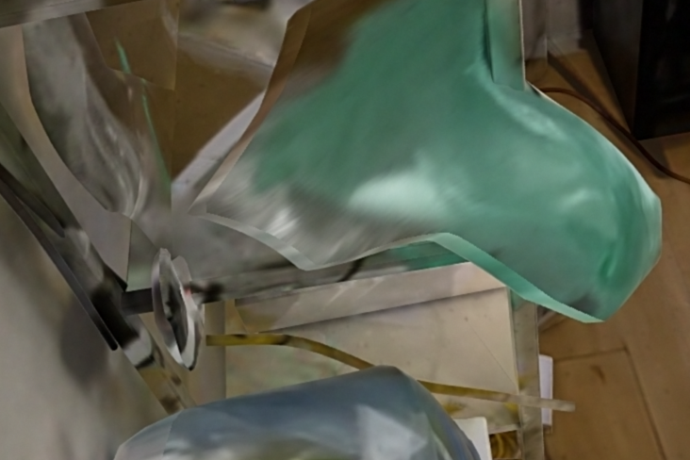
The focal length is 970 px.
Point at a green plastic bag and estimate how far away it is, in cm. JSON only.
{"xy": [509, 188], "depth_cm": 63.9}
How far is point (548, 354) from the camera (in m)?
1.407
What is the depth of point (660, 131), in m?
1.610
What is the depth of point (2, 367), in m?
0.701
